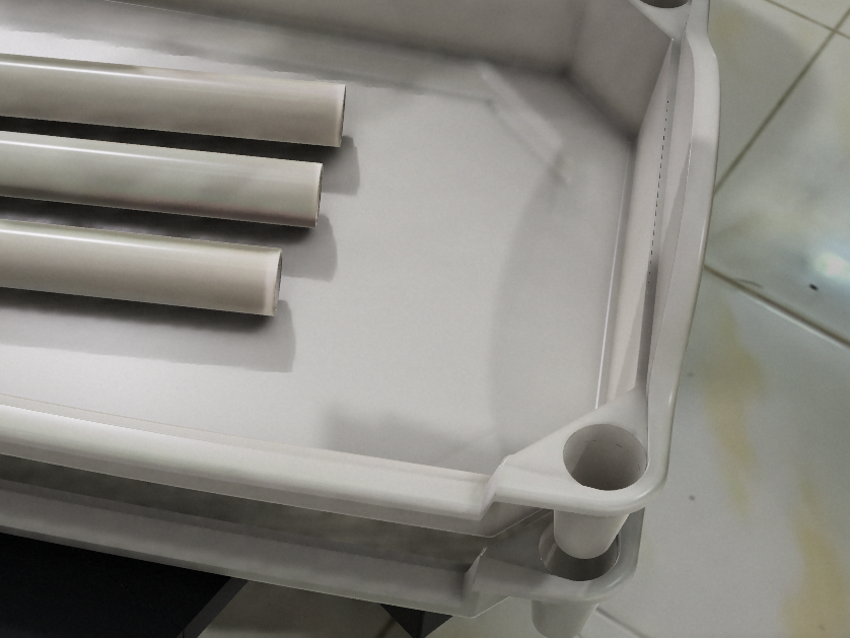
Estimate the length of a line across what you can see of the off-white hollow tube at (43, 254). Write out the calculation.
True size ≈ 2.6 cm
Edge pixels: (40, 291), (47, 224)
Size in pixels = √((47 − 40)² + (291 − 224)²) = 67 px
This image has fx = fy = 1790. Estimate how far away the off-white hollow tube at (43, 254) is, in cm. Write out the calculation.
Distance from the camera = focal length × true size / size in pixels = 1790 × 2.6 / 67 = 69.5 cm
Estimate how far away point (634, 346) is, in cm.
63.7
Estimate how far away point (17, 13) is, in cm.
80.8
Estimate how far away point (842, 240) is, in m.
1.38
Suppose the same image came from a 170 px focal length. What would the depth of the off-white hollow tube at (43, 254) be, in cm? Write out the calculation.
Distance from the camera = focal length × true size / size in pixels = 170 × 2.6 / 67 = 6.6 cm
